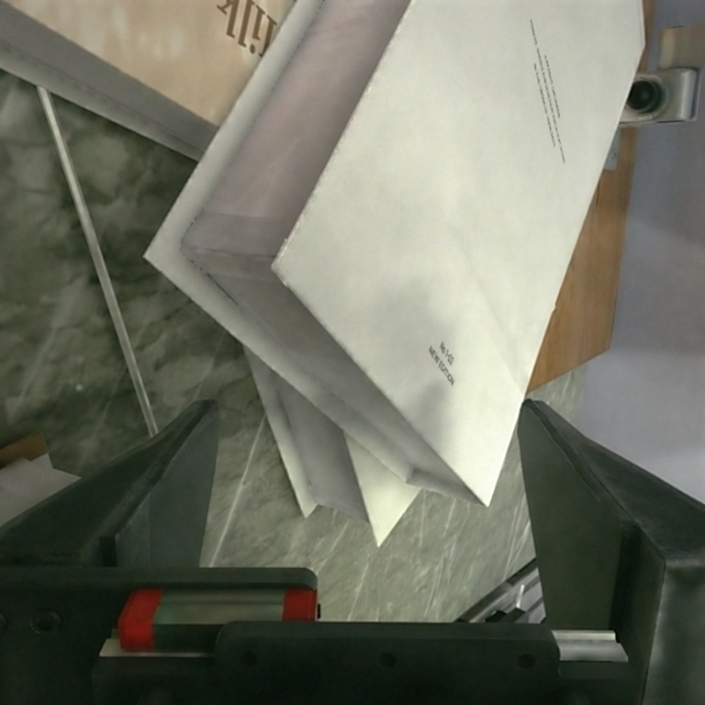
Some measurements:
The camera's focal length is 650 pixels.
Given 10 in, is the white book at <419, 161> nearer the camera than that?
yes
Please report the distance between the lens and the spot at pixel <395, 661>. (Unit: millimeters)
94 mm
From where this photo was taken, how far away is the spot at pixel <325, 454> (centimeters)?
28.2 cm
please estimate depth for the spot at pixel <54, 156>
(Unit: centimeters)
19.2 cm
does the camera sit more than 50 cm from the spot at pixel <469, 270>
no
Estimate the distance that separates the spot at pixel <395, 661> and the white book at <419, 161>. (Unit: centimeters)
13.0 cm
